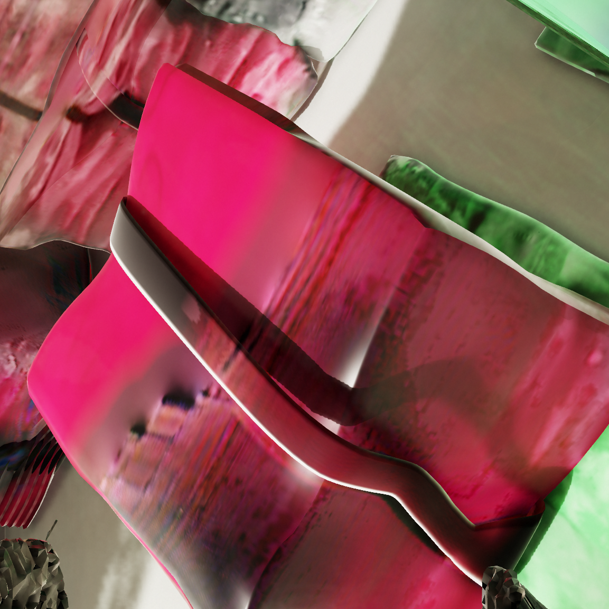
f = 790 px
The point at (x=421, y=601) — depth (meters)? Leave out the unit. 0.288
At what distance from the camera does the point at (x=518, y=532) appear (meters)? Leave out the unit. 0.281
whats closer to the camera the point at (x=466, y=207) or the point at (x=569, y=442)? point at (x=569, y=442)
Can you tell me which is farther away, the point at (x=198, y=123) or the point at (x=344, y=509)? point at (x=198, y=123)
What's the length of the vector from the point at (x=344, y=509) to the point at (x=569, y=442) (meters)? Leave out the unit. 0.088
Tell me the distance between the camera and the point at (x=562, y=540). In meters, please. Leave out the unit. 0.286
